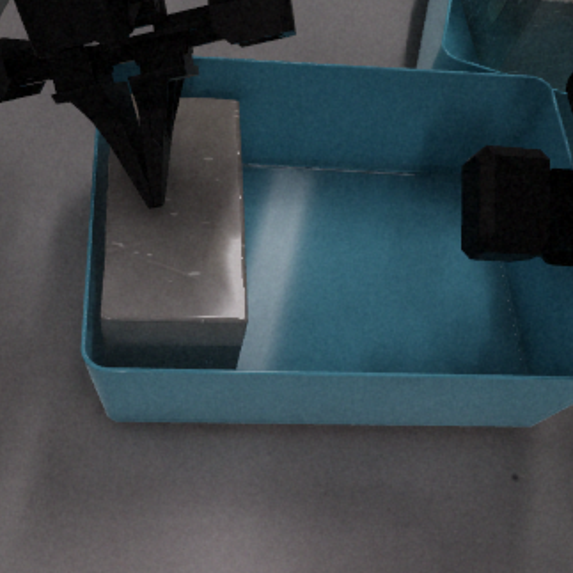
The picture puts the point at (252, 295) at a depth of 20.3 inches.
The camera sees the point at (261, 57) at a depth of 26.1 inches.
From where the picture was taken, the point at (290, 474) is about 18.0 inches away.
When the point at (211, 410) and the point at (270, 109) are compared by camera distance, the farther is the point at (270, 109).
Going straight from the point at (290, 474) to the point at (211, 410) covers 2.9 inches.
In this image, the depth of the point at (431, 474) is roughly 19.0 inches.
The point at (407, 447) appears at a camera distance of 19.3 inches.
